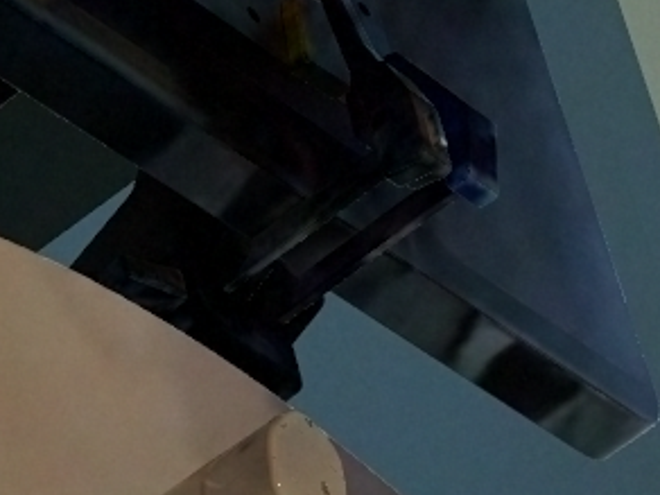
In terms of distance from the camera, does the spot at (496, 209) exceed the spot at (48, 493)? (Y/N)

Y

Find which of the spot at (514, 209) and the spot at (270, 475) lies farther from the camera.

the spot at (514, 209)

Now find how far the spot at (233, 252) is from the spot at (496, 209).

16 centimetres

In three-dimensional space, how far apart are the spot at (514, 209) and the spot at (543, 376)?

8 centimetres

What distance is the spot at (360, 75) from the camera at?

185 centimetres

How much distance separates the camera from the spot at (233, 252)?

184 centimetres

